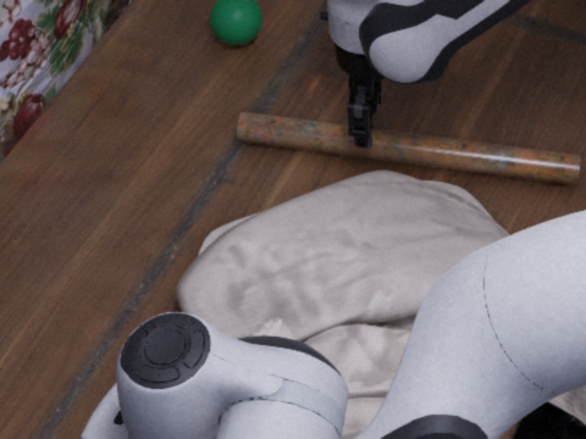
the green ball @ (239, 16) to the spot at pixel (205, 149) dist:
0.19 m
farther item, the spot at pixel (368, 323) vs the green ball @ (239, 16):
the green ball @ (239, 16)
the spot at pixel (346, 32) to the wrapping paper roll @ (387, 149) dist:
0.23 m
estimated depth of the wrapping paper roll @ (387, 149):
1.79 m
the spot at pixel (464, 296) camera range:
0.93 m
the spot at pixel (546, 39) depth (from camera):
1.94 m
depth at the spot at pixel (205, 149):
1.84 m
